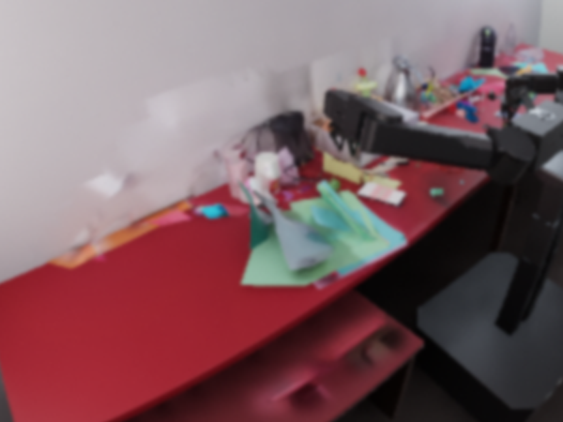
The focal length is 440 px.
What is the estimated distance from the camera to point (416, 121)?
1.653 m

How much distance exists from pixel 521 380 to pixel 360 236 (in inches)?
31.63

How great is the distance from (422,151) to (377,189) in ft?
1.312

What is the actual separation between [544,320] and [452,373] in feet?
1.392

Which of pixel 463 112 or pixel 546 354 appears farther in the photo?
pixel 463 112

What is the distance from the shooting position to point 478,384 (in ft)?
4.434

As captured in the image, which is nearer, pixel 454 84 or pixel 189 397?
pixel 189 397

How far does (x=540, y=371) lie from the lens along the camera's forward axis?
4.319 feet

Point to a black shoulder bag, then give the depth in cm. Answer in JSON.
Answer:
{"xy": [300, 146], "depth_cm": 156.2}

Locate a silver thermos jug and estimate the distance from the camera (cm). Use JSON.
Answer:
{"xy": [394, 93], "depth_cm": 174.2}

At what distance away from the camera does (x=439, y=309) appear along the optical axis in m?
1.614

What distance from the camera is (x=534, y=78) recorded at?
148.2 cm

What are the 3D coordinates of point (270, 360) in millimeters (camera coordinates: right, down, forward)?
(-25, 431, 1224)

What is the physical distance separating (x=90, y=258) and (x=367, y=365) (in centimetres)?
85.7

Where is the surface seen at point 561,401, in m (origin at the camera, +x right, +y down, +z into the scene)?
(1.120, 0.792, 1.425)

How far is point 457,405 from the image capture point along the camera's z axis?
1516mm

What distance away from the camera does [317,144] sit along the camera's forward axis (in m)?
1.660

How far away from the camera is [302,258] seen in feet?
3.777

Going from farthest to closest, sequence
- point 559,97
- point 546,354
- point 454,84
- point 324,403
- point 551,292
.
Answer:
point 454,84 → point 551,292 → point 546,354 → point 559,97 → point 324,403

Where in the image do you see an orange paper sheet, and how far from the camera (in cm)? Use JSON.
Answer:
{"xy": [114, 236], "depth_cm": 131.4}
